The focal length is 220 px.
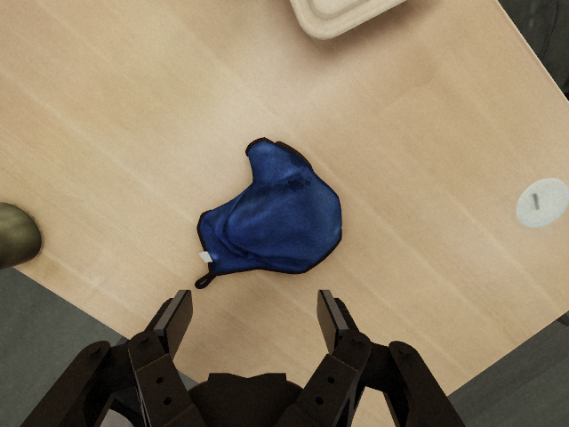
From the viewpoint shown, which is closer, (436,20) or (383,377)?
(383,377)

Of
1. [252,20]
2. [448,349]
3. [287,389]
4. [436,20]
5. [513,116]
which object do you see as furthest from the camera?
[448,349]

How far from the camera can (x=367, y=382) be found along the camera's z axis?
0.103m

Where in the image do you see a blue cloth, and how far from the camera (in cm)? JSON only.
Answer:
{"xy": [287, 213], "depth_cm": 23.4}

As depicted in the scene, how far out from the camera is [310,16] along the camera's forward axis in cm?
21.5

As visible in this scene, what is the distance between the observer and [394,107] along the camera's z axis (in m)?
0.297

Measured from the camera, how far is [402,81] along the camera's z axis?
0.291 metres

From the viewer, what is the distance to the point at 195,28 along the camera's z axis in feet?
0.818

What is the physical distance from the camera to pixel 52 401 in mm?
68

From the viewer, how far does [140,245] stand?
309mm

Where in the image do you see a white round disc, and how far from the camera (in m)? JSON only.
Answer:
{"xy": [556, 196], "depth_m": 0.352}

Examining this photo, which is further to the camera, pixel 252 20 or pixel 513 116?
pixel 513 116

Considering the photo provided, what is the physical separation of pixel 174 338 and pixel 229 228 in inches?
5.54

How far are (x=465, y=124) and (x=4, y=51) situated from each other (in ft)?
1.926

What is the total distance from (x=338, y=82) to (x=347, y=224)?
190 mm

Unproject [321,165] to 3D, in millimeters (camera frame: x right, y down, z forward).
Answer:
(47, -66, 307)

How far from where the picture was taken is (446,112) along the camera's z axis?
0.306 m

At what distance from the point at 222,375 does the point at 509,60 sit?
0.446 metres

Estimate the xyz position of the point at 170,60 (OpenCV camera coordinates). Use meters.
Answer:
(-0.143, -0.188, 0.255)
